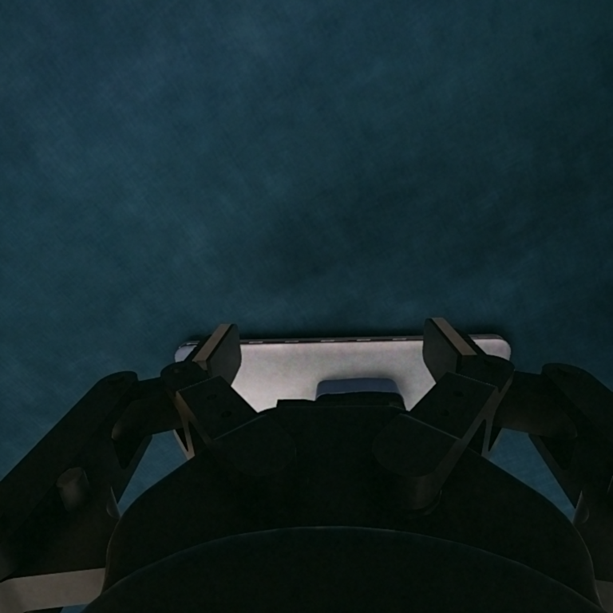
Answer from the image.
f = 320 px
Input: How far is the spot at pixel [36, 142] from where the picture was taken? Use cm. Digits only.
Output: 17.4
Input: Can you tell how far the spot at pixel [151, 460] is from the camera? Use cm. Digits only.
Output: 26.3
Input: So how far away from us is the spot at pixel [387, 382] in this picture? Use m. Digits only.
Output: 0.199
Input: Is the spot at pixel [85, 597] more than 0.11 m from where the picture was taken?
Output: Nope.
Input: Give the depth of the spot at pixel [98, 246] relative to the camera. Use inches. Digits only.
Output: 7.7
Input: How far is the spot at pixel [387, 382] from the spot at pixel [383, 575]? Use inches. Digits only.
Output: 7.2
